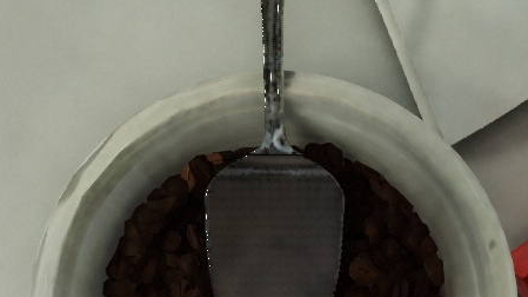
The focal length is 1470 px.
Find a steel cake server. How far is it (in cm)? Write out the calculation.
Position in the image: (288, 204)
Endpoints: (213, 289), (335, 289)
Apparent size = 335 − 213 = 122 px
Physical size ≈ 4.1 cm
Depth = focal length × physical size / apparent size = 1470 × 4.1 / 122 = 49.4 cm
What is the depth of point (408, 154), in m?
0.479
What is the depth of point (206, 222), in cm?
49.3
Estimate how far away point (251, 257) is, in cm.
49.5
